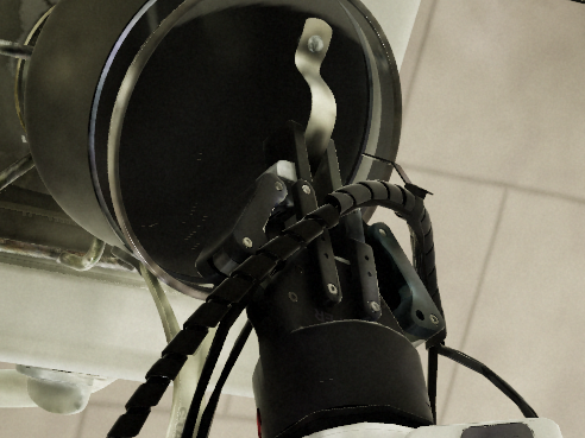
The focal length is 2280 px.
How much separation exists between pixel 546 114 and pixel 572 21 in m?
0.110

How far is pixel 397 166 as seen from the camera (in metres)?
1.070

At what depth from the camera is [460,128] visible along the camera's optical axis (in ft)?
8.383

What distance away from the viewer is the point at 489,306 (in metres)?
2.650

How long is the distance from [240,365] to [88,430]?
3.607ft

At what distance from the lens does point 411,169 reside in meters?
2.531

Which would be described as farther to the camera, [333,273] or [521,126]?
[521,126]

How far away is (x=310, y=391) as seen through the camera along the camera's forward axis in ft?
3.136

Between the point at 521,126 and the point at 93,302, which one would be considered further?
the point at 521,126

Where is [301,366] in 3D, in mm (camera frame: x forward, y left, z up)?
(964, -4, -62)

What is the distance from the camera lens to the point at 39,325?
121.9 centimetres

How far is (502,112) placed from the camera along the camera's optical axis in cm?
258.3

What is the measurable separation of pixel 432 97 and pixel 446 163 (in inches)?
3.23

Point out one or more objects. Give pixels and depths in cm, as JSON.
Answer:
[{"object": "grate", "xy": [19, 167], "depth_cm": 115.2}]

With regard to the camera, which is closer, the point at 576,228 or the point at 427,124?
the point at 427,124

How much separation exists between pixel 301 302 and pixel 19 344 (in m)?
0.268

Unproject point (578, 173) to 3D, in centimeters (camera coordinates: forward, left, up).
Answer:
(267.5, -33.4, 5.3)

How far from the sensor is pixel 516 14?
2.557 metres
